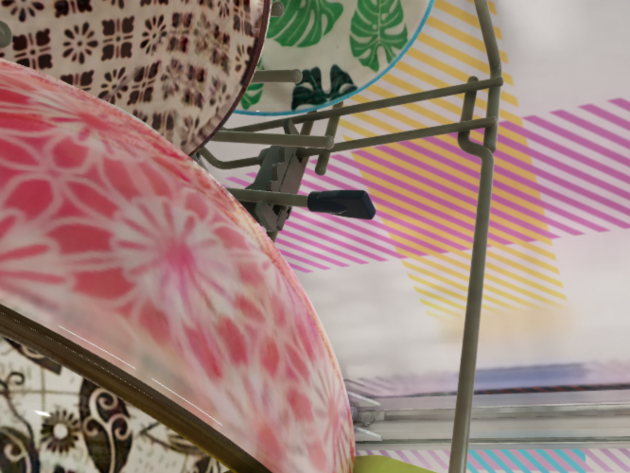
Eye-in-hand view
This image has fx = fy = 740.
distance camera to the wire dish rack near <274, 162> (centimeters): 30
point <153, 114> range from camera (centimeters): 17
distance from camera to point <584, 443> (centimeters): 50
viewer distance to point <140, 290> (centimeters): 6
